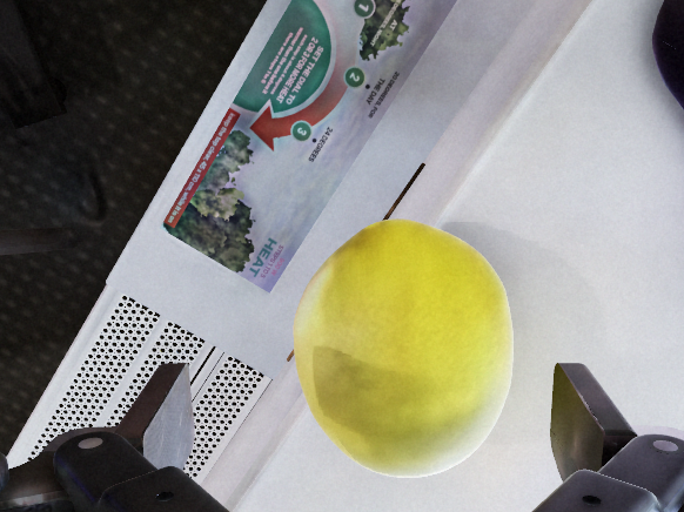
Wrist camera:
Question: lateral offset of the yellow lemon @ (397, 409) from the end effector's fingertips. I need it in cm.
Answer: right 0.7 cm

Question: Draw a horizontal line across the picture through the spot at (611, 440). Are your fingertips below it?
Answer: no

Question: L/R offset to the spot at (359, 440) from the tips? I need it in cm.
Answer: left 0.3 cm

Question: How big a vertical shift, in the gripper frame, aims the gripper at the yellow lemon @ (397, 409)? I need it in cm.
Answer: down 1.2 cm

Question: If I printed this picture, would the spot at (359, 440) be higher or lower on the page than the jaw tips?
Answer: lower

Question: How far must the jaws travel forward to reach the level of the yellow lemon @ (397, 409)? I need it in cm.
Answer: 1.1 cm

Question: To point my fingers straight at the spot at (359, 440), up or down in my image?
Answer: down

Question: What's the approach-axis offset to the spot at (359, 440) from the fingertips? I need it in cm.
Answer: 1.7 cm

